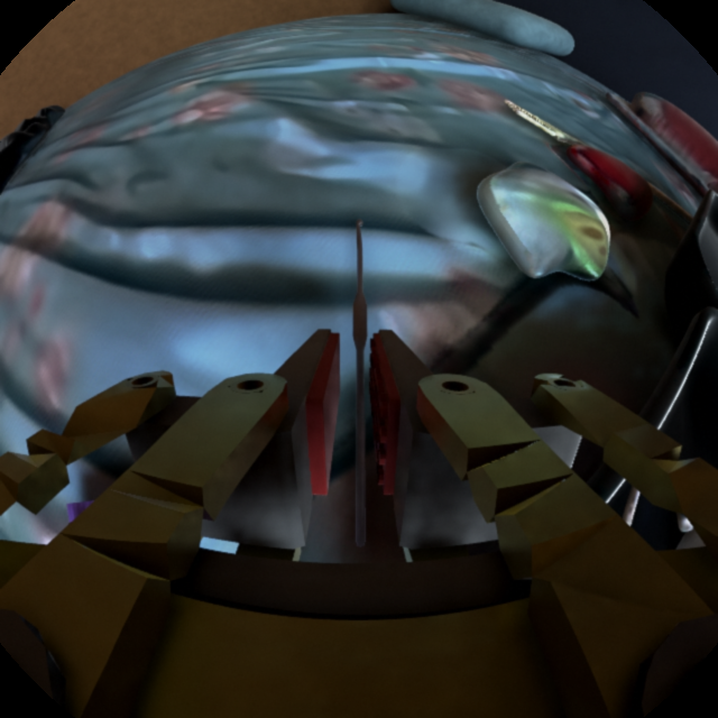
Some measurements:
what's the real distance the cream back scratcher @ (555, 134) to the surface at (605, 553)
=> 12.7 in
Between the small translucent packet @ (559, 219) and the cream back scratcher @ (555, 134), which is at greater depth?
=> The cream back scratcher
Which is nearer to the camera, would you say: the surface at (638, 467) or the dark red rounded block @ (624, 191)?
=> The surface at (638, 467)
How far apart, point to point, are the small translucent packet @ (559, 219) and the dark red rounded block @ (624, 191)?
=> 4.8 in
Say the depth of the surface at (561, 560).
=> 0.6 in
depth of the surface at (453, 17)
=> 18.1 in
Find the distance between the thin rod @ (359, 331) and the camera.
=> 4.7 in
